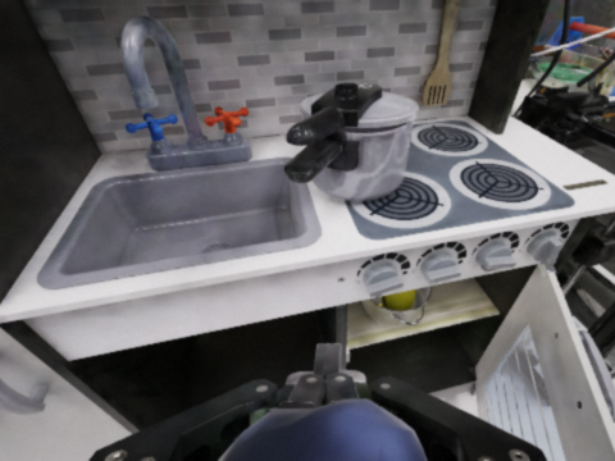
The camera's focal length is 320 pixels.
> left or right of the jaws: the grey cookware located at column 385, row 105
Use a full sentence.
In the photo, the grey cookware located at column 385, row 105 is found to the right of the gripper.
> Test item: indicate whether pixel column 26, row 169 is located left or right of the gripper. Use a full sentence.
Aligning the TCP with pixel column 26, row 169 requires a shift to the left.
> From fingertips to pixel column 390, row 74, what's the distance? Roughly is fine. Use a full sentence.
The gap from the gripper tips to pixel column 390, row 74 is around 18 in.
> How far should I advance the hand so its fingertips are level with the grey cookware located at column 385, row 105? Roughly is fine. Use a full sentence.
The grey cookware located at column 385, row 105 lies ahead of the gripper tips, along the gripper axis, by 6 in.
> Does the end effector have to travel left to line up with pixel column 595, row 185?
No
> What advance is still needed to bring the fingertips level with pixel column 595, row 185? Roughly is fine. Use a full sentence.
Pixel column 595, row 185 lies ahead of the gripper tips, along the gripper axis, by 9 in.
> How much more must the gripper move forward for its fingers to be level with pixel column 26, row 169? Roughly is fine. Use a full sentence.
Ignoring sideways offset, pixel column 26, row 169 is ahead of the fingertips along the tool axis by 6 in.
